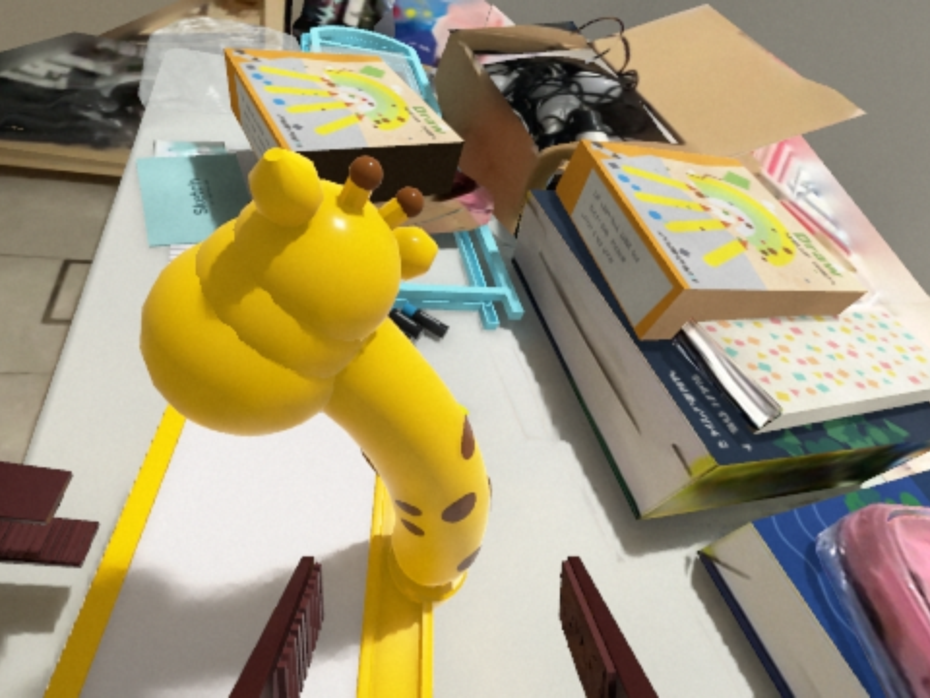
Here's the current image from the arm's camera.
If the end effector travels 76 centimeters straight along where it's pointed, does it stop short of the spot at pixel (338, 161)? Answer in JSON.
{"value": false}
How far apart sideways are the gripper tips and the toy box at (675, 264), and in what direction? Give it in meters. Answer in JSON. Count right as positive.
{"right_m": 0.179}
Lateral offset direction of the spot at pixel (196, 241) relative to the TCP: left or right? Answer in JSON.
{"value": "left"}
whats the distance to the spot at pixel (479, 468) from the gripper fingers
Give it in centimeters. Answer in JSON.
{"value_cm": 4.4}
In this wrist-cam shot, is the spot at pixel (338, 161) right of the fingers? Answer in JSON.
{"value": false}
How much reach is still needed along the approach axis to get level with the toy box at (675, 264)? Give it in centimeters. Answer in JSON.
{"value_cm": 23.3}
